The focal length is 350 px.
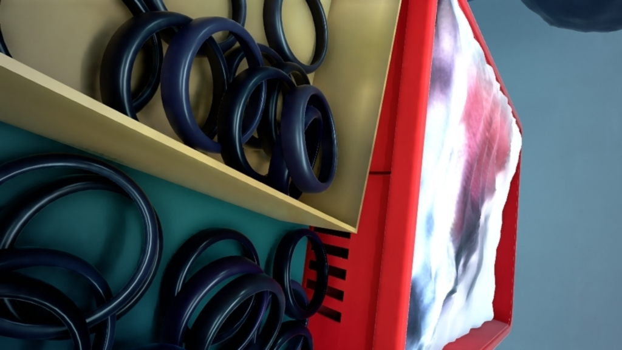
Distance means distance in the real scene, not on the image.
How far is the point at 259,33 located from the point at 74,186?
177 millimetres

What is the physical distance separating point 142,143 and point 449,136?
0.334 metres

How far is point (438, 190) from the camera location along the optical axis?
0.386m

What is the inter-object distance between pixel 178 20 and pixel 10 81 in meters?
0.096

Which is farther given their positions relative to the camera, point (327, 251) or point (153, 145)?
point (327, 251)

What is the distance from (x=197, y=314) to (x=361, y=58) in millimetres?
251

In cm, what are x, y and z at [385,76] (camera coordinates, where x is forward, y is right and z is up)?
(30.4, 6.4, 8.5)

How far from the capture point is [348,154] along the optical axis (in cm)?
29.7

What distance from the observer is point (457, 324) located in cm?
53.2

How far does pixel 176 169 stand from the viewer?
0.175 meters

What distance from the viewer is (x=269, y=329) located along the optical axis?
0.272 m

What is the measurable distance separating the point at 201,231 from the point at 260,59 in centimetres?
12.1

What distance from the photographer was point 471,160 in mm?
456

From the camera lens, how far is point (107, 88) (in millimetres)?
165

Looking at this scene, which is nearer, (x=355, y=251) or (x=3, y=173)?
(x=3, y=173)

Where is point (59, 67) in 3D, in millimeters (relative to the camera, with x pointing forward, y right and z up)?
(167, -119, 51)

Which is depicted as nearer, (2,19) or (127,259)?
(2,19)

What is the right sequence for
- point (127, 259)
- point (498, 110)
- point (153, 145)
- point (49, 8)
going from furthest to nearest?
point (498, 110)
point (127, 259)
point (49, 8)
point (153, 145)

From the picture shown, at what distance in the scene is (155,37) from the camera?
0.628 ft

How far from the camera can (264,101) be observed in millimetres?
244

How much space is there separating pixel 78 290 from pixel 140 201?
59 mm

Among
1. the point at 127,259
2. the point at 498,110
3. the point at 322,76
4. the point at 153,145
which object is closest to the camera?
the point at 153,145

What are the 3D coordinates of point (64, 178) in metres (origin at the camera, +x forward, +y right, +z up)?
(0.165, -0.115, -0.002)
